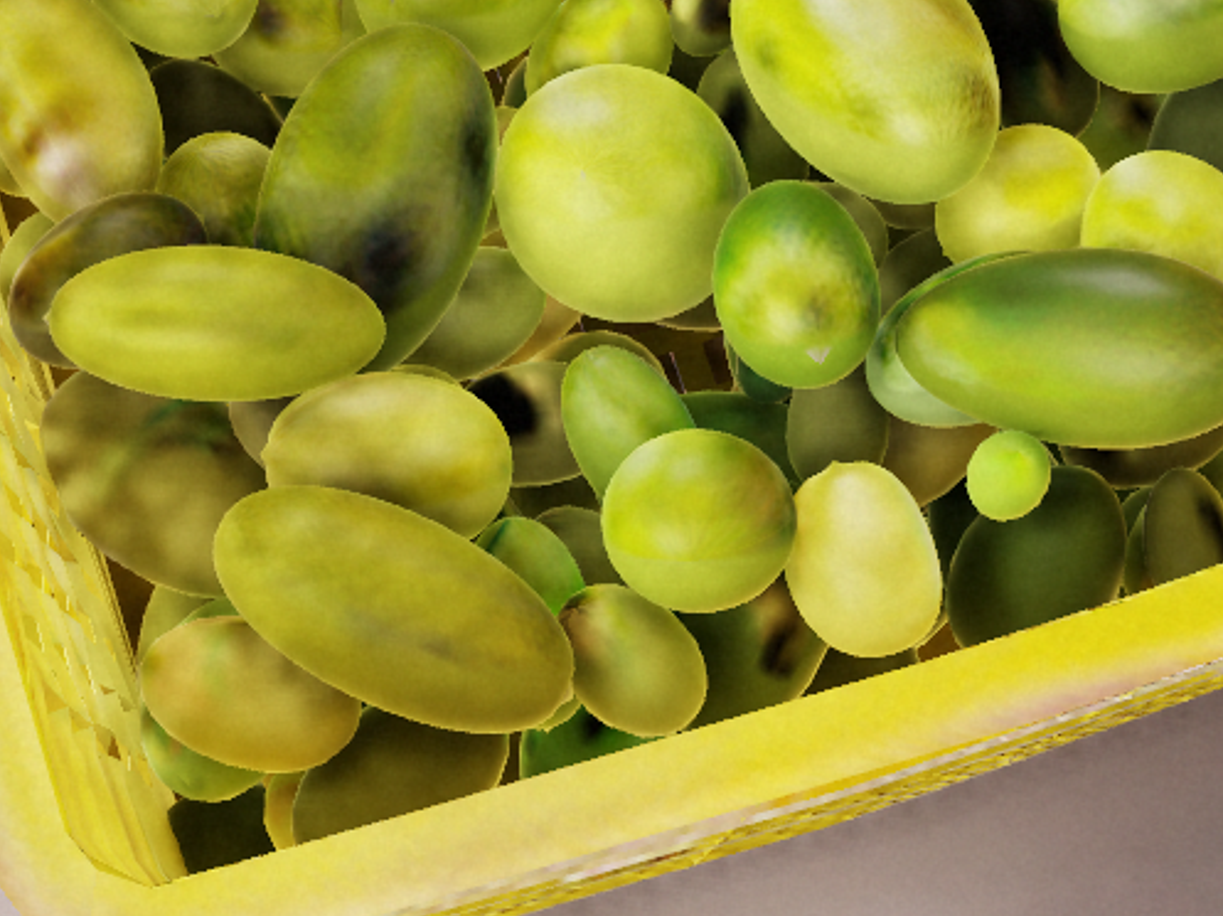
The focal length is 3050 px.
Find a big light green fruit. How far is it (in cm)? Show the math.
Pixel: (621, 203)
Endpoints: (573, 307), (660, 74)
Size in pixels = √((660 − 573)² + (307 − 74)²) = 249 px
Physical size ≈ 5.6 cm
Depth = focal length × physical size ÷ size in pixels = 3050 × 5.6 ÷ 249 = 68.6 cm
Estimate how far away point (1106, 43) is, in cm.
67.5
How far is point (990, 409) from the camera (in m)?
0.621
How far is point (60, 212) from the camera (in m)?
0.696
